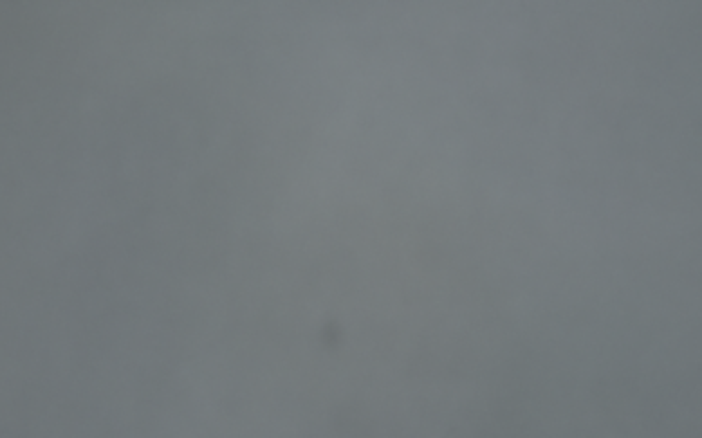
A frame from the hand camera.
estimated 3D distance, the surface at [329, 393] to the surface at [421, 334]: 2 cm
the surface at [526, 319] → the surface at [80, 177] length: 9 cm
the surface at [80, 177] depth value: 22 cm
